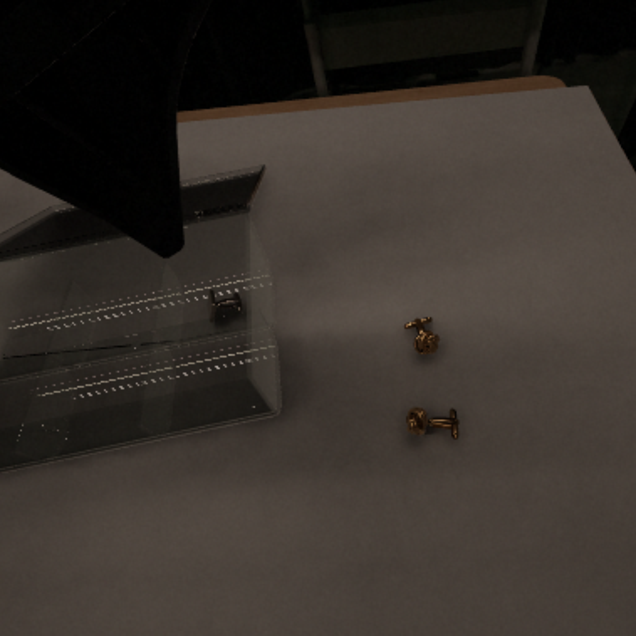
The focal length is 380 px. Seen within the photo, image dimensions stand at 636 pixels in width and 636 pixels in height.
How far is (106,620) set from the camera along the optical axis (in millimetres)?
157

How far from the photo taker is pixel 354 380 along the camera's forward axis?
8.19 inches

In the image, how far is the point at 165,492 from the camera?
19.1 cm

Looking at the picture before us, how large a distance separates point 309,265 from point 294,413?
0.11m

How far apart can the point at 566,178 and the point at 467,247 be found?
0.345 feet

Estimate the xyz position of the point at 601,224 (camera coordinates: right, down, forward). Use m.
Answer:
(0.194, -0.062, 0.244)

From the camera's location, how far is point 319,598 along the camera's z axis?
0.460 feet

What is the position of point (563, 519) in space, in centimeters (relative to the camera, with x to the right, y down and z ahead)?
(10.6, 8.6, 13.4)

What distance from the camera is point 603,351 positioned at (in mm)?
182

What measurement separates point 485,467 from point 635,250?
0.18 metres

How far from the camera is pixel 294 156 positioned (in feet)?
1.24

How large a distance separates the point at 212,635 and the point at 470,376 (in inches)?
6.60

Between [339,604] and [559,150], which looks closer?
[339,604]

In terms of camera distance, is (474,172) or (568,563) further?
(474,172)

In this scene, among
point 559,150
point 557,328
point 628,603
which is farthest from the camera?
point 559,150

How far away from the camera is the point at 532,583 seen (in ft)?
0.40

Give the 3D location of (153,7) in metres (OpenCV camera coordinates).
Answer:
(-0.044, -0.087, 0.144)

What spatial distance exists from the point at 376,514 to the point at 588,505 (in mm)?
94

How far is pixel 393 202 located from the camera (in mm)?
306

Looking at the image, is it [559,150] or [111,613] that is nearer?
[111,613]

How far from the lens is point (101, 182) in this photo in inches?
6.96

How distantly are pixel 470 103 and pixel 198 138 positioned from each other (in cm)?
25.9

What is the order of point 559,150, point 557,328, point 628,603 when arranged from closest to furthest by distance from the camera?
point 628,603 < point 557,328 < point 559,150
